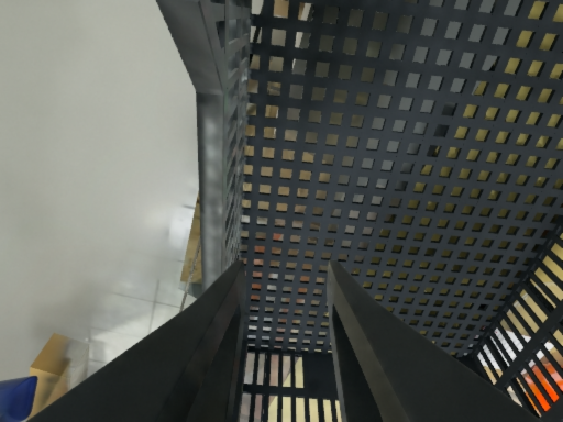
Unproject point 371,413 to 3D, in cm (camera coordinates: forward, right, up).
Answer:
(8.5, 2.4, -5.4)

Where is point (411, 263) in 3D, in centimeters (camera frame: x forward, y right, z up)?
(29.2, 11.8, -4.7)

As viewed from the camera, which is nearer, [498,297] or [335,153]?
[335,153]

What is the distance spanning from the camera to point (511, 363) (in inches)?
11.66

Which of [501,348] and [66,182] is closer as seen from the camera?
[501,348]

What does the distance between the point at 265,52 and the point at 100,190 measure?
115.6cm

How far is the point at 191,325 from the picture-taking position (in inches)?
2.67

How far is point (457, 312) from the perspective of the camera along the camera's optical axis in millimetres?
321

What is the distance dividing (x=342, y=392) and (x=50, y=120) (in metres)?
1.25

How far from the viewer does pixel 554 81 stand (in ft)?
0.68

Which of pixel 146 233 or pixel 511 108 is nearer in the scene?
pixel 511 108

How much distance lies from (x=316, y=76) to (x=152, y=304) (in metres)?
1.52

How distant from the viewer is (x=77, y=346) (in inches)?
64.36

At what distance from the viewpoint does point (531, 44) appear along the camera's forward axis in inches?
7.73

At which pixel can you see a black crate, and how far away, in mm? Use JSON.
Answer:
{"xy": [221, 79], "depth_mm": 115}

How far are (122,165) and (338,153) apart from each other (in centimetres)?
105.5

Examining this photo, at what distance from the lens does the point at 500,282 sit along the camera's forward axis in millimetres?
302

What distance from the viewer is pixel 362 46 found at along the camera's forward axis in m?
0.20
